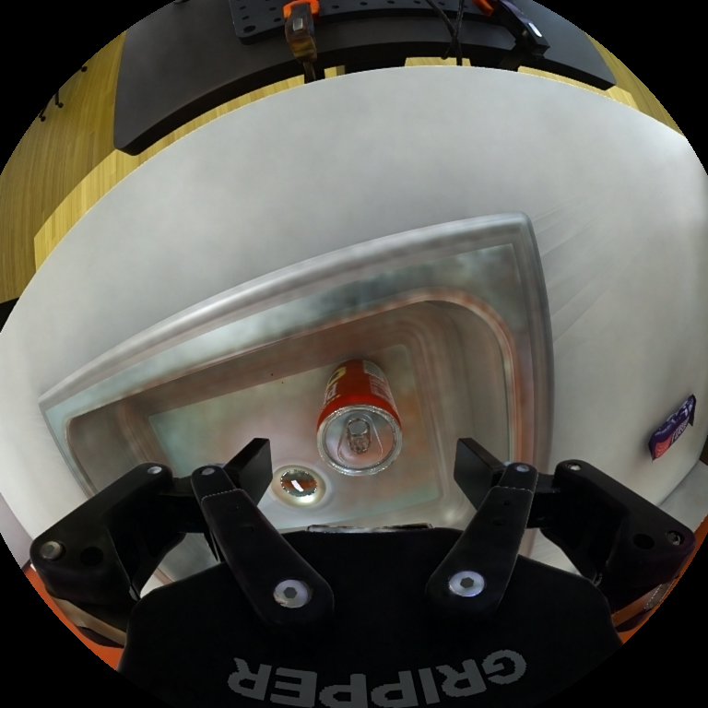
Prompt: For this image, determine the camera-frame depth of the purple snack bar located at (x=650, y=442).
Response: 15.4 centimeters

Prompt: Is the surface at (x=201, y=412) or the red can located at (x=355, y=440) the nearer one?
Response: the red can located at (x=355, y=440)

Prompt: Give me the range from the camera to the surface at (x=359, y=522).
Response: 30.7 centimeters

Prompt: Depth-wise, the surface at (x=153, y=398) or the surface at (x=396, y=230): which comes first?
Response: the surface at (x=396, y=230)

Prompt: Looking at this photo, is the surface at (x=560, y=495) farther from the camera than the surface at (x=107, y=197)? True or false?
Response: false

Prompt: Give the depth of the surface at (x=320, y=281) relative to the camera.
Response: 13.1 centimeters

